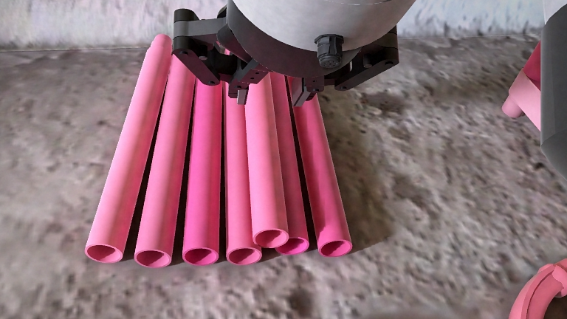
Operator: Depth reading at the pink tube at 205,207?
Robot: 351 mm
Operator: distance from the spot at pixel 276,187 to the pink tube at 205,207?
Robot: 53 mm
Operator: What's the camera depth reading for the spot at pixel 275,52?
Robot: 225 mm
Operator: How far back from the lens is the spot at pixel 320,19?
Robot: 176 mm
Operator: Is the spot at pixel 276,187 less than 200 mm away from where the picture was taken? Return a boolean.
Robot: false
Operator: the depth at the spot at pixel 201,241?
Robot: 332 mm
